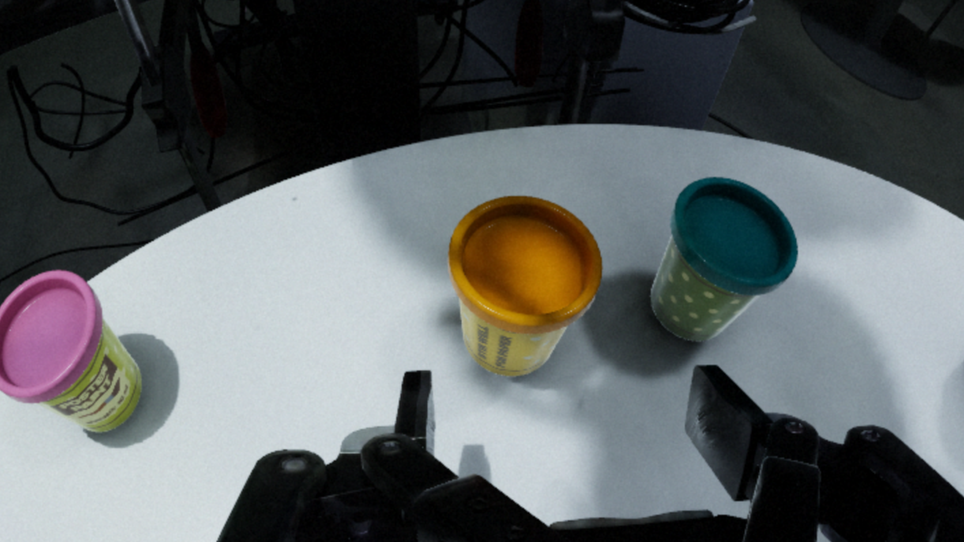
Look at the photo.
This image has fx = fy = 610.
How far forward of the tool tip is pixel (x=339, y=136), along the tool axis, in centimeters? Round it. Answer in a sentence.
Projected onto the approach axis, the distance from the fingertips to pixel (x=339, y=136) comes to 32 centimeters.
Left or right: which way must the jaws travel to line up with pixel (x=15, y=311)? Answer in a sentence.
In the photo, pixel (x=15, y=311) is found to the left of the gripper.
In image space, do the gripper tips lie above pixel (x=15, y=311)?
No.
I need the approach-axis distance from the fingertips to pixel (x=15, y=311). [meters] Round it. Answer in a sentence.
Along where the gripper points, the separation between its tips and pixel (x=15, y=311) is 0.03 meters.
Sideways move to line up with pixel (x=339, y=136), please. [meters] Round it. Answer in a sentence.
To be in line with pixel (x=339, y=136), the fingertips should slide 0.11 meters to the left.
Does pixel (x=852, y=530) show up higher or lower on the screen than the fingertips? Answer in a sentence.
Pixel (x=852, y=530) is lower in the picture.
